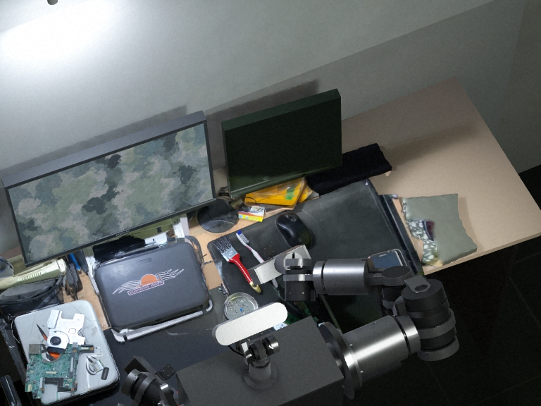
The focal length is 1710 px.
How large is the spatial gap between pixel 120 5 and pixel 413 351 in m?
1.018

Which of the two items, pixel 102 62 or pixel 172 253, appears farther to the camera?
pixel 172 253

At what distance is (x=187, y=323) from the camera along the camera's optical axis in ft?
14.404

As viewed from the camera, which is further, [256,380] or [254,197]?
[254,197]

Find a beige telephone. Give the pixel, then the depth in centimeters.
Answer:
(56, 271), 437.6 centimeters

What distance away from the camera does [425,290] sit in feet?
12.188

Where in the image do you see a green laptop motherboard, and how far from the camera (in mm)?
(36, 373), 4259 mm

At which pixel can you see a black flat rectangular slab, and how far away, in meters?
(414, 262), 4.465 meters

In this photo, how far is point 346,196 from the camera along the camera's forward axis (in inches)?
180.63

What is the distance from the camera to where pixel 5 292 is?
14.310 feet

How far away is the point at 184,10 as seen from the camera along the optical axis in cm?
398.2

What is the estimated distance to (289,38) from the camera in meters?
4.271

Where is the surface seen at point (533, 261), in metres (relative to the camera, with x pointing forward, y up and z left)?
(5.345, -0.184, -0.823)

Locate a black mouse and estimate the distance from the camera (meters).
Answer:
(292, 225), 4.495 meters

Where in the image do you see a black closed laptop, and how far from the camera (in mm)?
[150, 300], 4381 mm

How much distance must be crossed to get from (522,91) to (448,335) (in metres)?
1.514

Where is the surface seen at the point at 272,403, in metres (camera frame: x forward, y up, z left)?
(3.553, -0.417, -0.005)

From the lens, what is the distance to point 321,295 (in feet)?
14.518

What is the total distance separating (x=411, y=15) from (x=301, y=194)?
1.846 ft

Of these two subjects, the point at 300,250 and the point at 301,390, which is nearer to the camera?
the point at 301,390

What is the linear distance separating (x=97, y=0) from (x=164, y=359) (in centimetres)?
100.7

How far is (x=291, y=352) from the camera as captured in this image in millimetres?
3614
